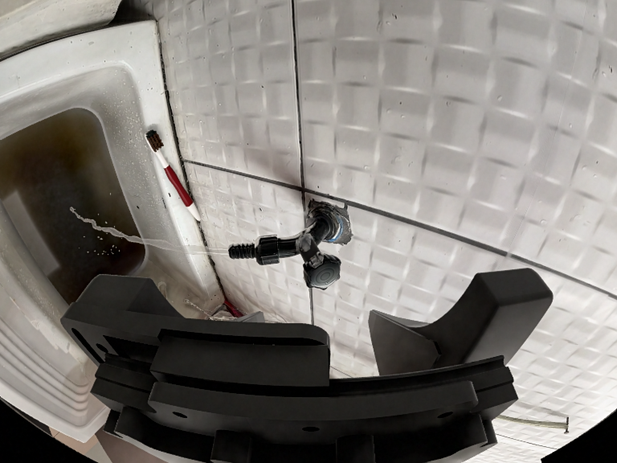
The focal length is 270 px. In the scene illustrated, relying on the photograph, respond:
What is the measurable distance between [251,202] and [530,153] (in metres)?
0.29

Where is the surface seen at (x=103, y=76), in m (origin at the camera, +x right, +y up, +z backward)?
(-0.278, 0.210, -0.256)

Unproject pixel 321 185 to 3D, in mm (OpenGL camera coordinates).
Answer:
(12, 43, -255)

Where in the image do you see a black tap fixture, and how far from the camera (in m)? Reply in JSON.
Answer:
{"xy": [323, 269], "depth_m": 0.203}

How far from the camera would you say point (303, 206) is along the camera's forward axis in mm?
284

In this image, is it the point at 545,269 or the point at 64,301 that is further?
the point at 64,301

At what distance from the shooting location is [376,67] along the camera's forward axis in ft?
0.55

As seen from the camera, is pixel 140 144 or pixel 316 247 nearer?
pixel 316 247

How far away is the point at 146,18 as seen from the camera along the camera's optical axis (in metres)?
0.25

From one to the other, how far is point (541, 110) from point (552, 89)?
1.6 cm

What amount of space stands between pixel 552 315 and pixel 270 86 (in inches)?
13.28

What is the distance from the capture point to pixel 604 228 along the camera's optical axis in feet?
0.38

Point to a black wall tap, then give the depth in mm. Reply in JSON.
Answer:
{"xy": [328, 230], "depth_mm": 262}

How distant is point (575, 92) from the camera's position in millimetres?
94

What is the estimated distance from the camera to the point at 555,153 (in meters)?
0.12

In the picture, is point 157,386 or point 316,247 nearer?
point 157,386

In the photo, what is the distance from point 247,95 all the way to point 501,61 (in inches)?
8.76

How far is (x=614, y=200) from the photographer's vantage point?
104mm

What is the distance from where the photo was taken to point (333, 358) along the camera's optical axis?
1.438 ft
